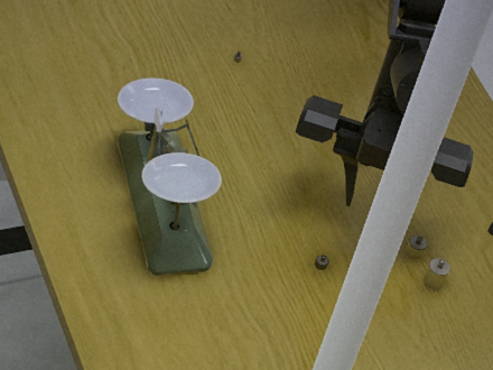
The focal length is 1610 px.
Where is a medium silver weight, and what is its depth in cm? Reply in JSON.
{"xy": [415, 250], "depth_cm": 175.9}
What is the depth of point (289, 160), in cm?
183.5
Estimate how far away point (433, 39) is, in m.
0.76
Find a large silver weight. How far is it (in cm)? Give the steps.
Location: (437, 269)
Edge pixels: (427, 269), (446, 278)
Apparent size = sqrt((446 - 427)^2 + (278 - 269)^2) = 21 px
Real size: about 2.3 cm
Depth = focal length * real size / apparent size = 1610 * 2.3 / 21 = 176.3 cm
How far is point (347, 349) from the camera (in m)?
0.93
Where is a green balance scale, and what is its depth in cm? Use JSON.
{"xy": [183, 238], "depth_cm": 170.0}
